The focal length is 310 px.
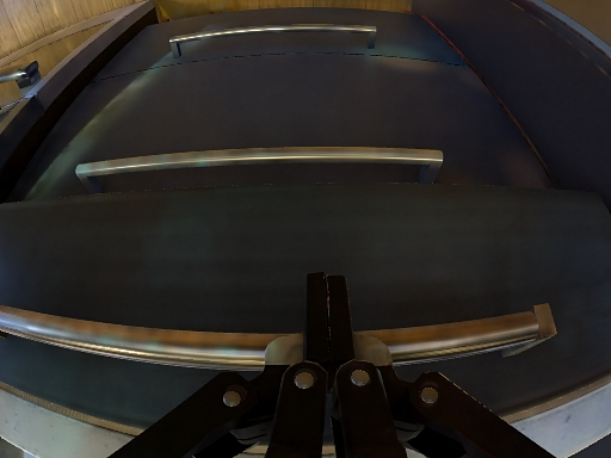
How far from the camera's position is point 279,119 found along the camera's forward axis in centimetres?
31.8

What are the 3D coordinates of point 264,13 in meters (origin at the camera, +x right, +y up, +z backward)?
(-0.088, 0.460, -0.554)

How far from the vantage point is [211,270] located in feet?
0.553

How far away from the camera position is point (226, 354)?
0.355ft

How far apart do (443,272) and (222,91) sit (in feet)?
1.089

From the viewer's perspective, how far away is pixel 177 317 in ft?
0.498

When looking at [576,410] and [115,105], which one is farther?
[115,105]

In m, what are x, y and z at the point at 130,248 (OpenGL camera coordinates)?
(-0.111, -0.013, -0.177)

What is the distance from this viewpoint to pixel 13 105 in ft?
0.975

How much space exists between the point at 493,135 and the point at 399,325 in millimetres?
288

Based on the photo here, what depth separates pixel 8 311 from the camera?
0.365ft

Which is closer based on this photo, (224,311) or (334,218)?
(224,311)

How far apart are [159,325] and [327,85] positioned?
330mm

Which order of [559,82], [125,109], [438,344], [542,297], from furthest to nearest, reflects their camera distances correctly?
[125,109], [559,82], [542,297], [438,344]

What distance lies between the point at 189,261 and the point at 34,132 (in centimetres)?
38.5

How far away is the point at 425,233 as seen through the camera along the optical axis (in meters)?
0.181

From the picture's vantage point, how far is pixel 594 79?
0.186 m

